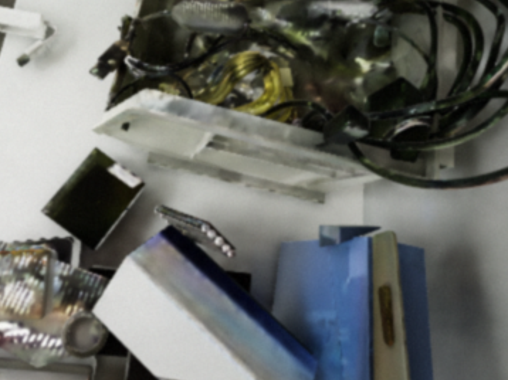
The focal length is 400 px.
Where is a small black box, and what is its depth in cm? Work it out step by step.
Pixel: (92, 190)
Edge pixels: (68, 231), (119, 164)
Span in pixels = sqrt((119 - 68)**2 + (231 - 164)**2) = 84 px
True span ~ 7.8 cm
Depth = focal length * true span / span in pixels = 400 * 7.8 / 84 = 37.1 cm
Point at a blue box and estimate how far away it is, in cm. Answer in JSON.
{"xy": [359, 356], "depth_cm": 25.9}
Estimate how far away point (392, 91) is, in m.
0.31
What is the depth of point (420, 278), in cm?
27.8
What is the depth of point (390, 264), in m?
0.26
